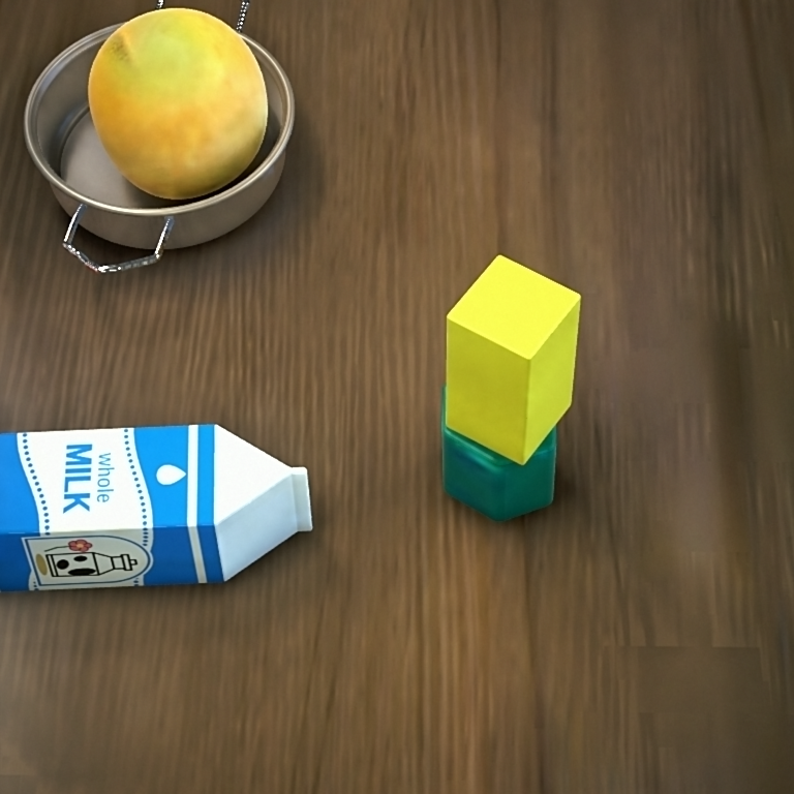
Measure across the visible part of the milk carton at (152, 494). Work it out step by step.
Physical size ≈ 5.4 cm
Edge pixels: (150, 427), (157, 585)
Apparent size = √((157 - 150)² + (585 - 427)²) = 158 px
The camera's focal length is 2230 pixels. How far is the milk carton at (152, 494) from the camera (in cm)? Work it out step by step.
Distance from the camera = focal length · physical size / apparent size = 2230 · 5.4 / 158 = 76.2 cm
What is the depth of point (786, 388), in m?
0.786
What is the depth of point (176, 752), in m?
0.713
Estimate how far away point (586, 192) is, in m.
0.837
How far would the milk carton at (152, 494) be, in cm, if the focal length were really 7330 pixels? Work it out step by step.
Distance from the camera = focal length · physical size / apparent size = 7330 · 5.4 / 158 = 250.5 cm
